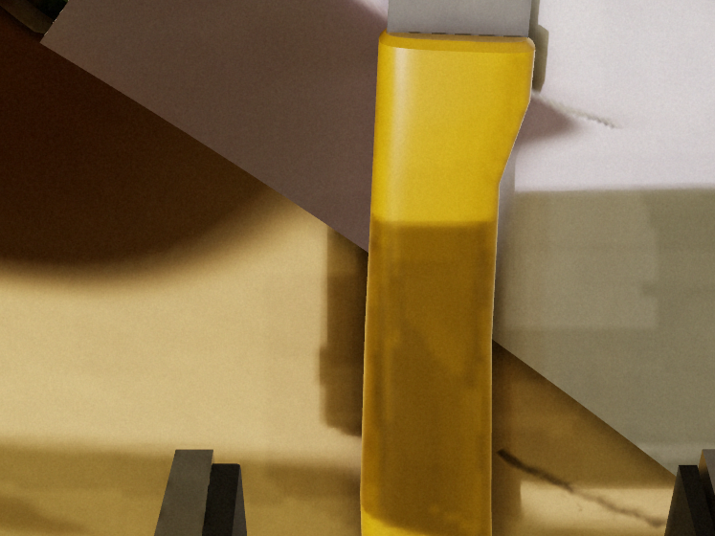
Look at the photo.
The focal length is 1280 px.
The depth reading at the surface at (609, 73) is seventeen centimetres.
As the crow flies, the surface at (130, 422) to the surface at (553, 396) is seven centimetres.
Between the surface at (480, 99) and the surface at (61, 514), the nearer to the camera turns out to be the surface at (480, 99).
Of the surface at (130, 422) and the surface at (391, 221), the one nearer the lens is the surface at (391, 221).
